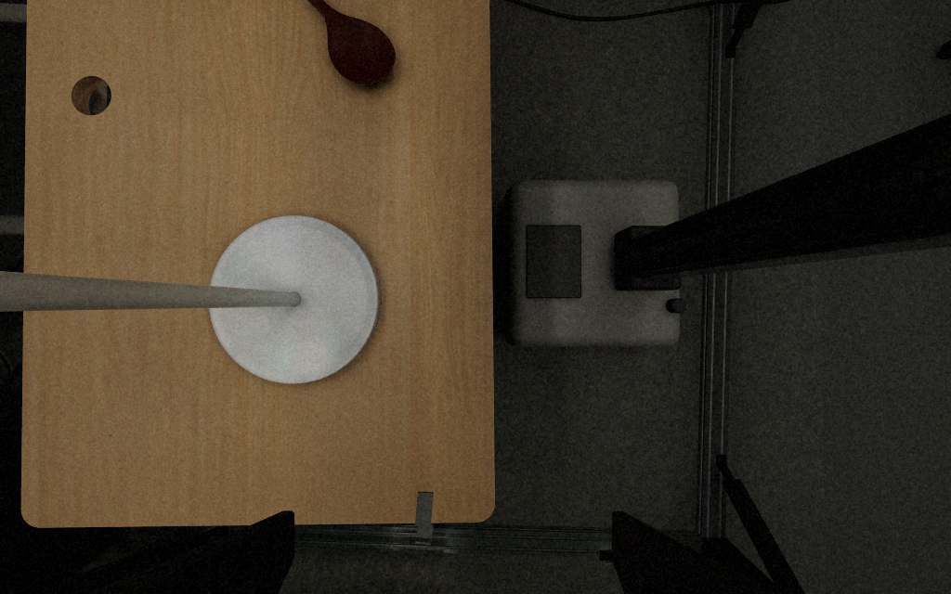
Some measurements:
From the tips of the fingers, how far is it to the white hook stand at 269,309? 37.5 cm
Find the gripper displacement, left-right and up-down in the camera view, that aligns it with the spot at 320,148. Left 19.2 cm and up 25.1 cm
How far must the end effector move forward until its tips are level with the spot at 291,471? 28.3 cm
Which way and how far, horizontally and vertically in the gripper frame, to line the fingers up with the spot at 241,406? Left 29.1 cm and down 7.8 cm
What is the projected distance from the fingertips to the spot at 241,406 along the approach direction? 28.5 cm
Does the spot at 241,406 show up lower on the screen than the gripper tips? No
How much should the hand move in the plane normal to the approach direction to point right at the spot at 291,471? Left 22.7 cm and down 16.0 cm
